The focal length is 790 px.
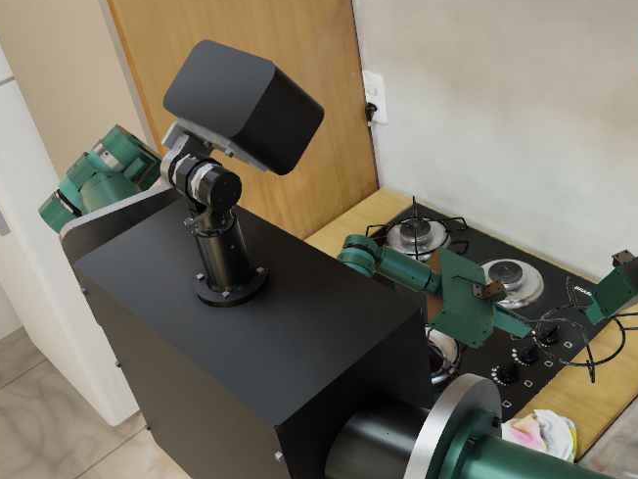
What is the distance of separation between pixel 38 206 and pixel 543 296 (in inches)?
51.26

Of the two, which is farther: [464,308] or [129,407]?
[129,407]

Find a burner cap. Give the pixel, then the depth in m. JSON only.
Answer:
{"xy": [510, 275], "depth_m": 1.506}

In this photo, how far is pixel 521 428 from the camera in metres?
1.23

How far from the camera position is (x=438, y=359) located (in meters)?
1.38

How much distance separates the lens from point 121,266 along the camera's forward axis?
771mm

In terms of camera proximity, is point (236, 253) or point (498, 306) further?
point (498, 306)

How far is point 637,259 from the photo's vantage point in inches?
40.95

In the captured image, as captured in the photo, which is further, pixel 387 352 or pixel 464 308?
pixel 464 308

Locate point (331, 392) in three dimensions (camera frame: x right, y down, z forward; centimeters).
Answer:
(0.9, 11.7, 61.1)

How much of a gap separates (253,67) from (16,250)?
5.743ft

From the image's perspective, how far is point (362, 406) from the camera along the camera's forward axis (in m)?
0.65

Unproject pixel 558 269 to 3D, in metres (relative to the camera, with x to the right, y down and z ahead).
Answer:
(0.469, 0.059, 1.548)

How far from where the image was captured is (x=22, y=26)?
5.309 feet

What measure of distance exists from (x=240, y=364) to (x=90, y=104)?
3.460 feet

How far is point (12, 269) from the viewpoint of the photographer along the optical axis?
240.5 cm

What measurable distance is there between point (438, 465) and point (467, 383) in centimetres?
6.8

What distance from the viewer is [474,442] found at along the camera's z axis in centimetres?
58.6

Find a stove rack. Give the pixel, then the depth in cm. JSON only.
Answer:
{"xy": [583, 332], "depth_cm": 121.3}
